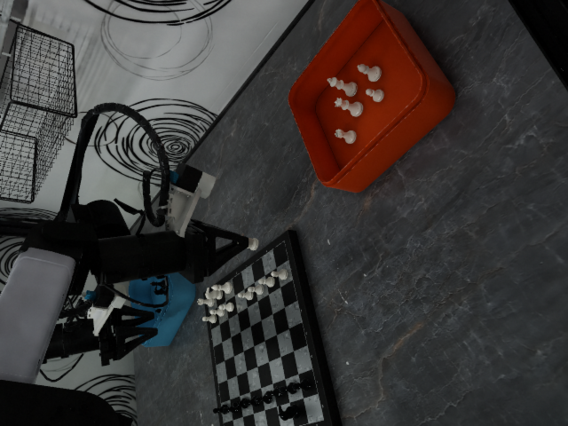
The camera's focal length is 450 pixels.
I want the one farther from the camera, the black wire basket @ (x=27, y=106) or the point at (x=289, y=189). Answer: The point at (x=289, y=189).
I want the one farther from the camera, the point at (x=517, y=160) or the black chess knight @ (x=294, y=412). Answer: The black chess knight @ (x=294, y=412).
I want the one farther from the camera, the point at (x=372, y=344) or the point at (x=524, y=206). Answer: The point at (x=372, y=344).
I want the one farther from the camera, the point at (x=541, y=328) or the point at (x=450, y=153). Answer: The point at (x=450, y=153).
